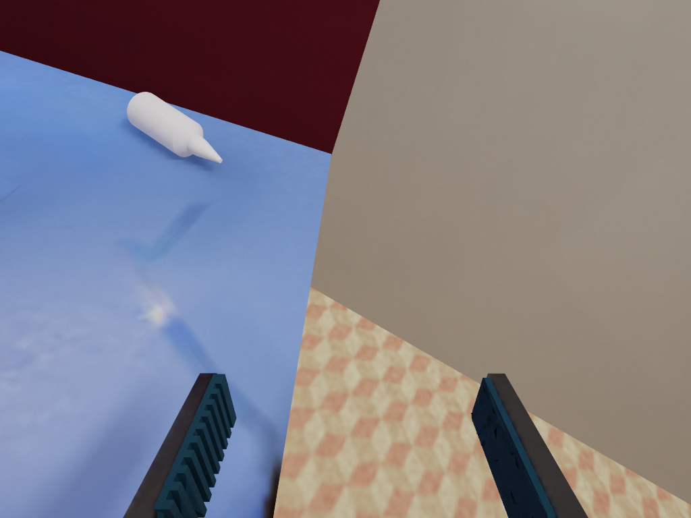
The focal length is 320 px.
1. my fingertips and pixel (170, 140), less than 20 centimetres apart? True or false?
false
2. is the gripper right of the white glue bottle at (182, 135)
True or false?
true
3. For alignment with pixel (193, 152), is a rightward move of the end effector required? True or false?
false
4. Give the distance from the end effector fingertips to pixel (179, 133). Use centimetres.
26.5 centimetres
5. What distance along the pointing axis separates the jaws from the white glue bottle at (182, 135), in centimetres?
21.5 centimetres
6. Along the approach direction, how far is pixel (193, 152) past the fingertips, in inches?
8.5 inches
